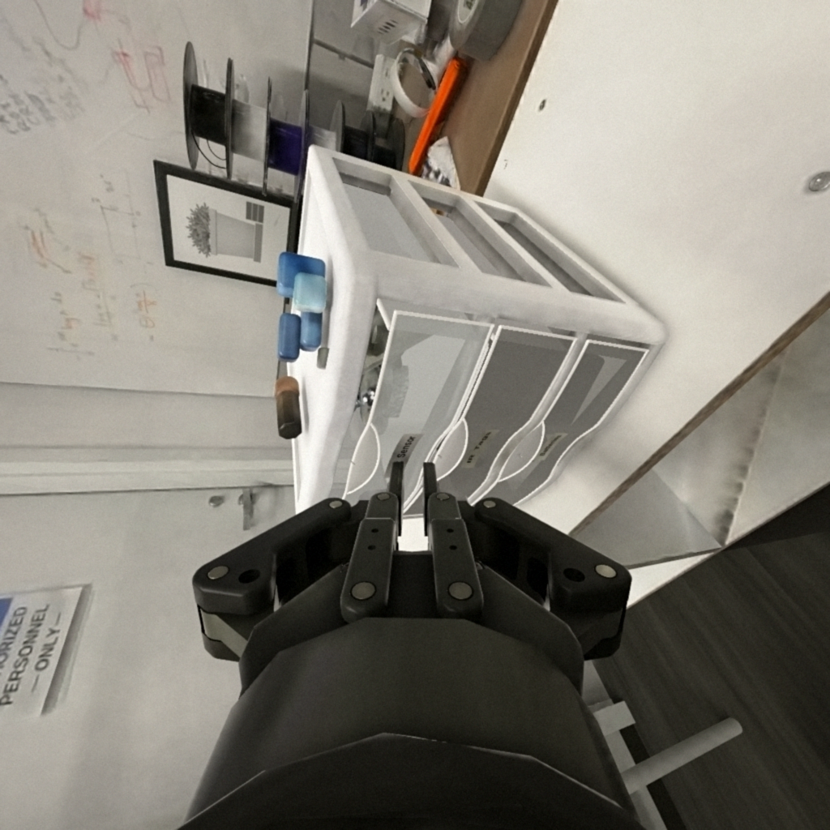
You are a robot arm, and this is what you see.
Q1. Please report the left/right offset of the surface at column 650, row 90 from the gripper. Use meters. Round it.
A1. It's 0.14 meters to the right.

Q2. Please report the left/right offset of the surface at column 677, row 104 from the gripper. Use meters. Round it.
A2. It's 0.14 meters to the right.

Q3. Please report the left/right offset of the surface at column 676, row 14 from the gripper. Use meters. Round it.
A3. It's 0.14 meters to the right.

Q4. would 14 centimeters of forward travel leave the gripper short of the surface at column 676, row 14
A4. no

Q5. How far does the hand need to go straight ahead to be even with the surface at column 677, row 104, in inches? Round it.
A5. About 2 inches.

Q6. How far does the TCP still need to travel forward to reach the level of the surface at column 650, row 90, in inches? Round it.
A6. 3 inches more.

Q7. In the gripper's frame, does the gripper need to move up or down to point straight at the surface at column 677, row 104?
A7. Move the gripper up.

